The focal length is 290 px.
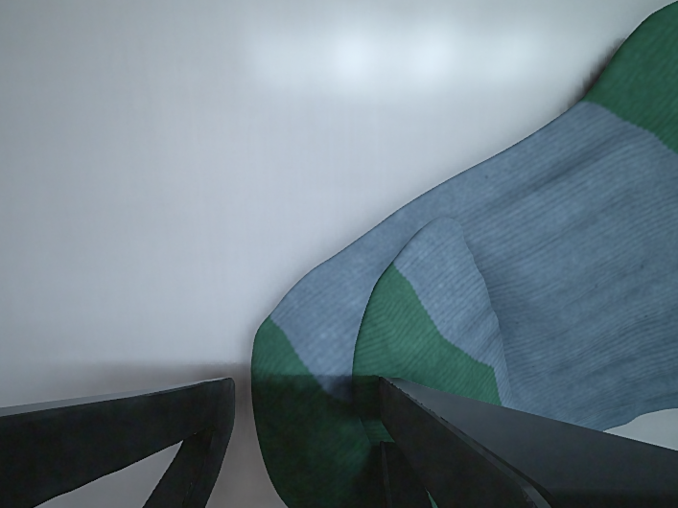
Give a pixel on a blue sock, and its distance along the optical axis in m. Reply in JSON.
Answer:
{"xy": [454, 331], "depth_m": 0.080}

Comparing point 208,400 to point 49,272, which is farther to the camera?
point 49,272

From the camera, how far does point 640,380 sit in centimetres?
8.9

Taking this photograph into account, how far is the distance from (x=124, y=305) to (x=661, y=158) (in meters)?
0.159

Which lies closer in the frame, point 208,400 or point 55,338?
point 208,400

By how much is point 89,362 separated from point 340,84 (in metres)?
0.118

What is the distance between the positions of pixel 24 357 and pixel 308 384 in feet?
0.321

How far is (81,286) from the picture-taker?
9.2cm

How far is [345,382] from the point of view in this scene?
0.074 metres

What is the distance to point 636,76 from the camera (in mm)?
70

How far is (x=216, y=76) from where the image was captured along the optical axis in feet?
0.262

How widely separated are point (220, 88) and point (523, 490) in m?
0.097

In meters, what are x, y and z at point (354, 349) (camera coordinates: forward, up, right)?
(0.077, -0.025, 0.004)

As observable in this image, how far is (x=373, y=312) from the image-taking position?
77 millimetres

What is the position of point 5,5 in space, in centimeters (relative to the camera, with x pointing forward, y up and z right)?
(7.7, 6.6, -8.8)

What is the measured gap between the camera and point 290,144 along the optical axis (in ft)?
0.274

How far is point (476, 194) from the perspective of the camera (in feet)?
0.265
